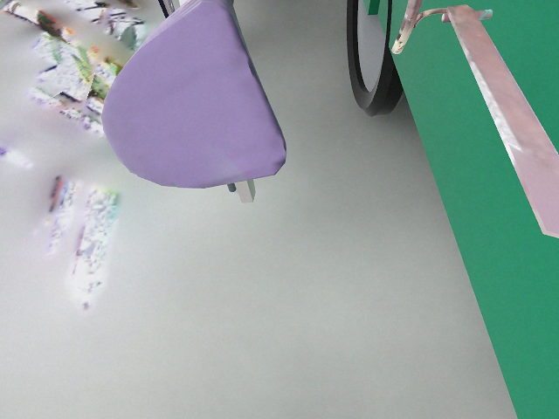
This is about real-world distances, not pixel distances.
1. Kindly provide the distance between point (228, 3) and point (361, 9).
Around 0.997 m
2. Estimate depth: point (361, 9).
Around 1.149 m
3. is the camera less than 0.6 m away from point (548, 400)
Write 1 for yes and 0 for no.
1
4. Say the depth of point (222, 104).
Around 0.310 m
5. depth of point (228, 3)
Around 0.304 m
